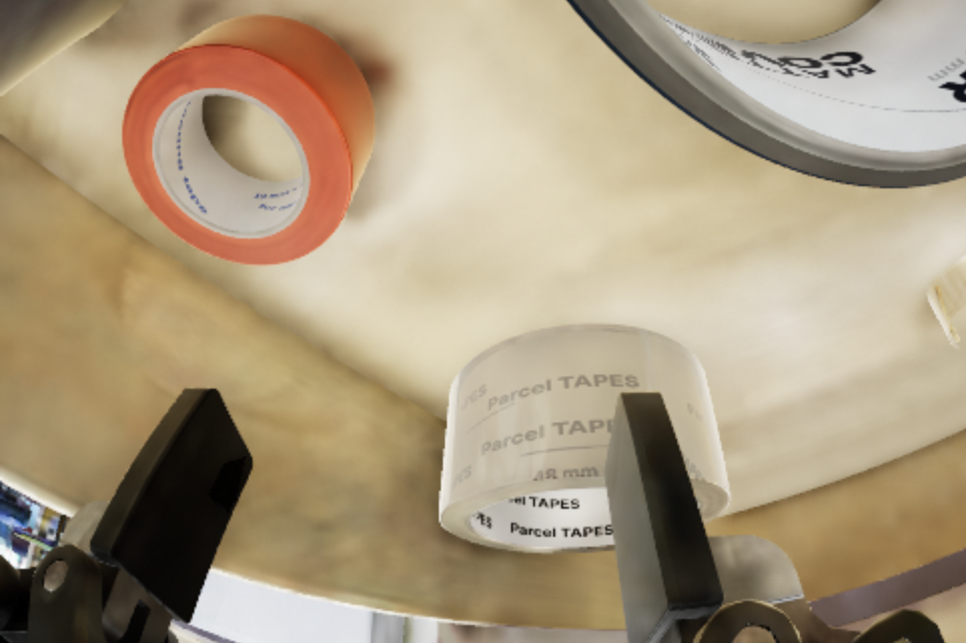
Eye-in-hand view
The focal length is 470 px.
Lining my fingers up with the small red tape roll near column 331, row 95 takes a sideways move of 0.5 inches left.
Seen from the wrist camera, the spot at column 838, row 397 is offset from the fingertips by 6.6 inches right.
Moving straight along its axis, the tool tip reaches the level of the small red tape roll near column 331, row 95 after 0.7 inches.
Along the tool axis, the spot at column 407, row 31 sits beyond the tool tip by 1.2 inches.
Measured along the approach axis, the fingertips are short of the spot at column 335, row 329 by 2.3 inches.
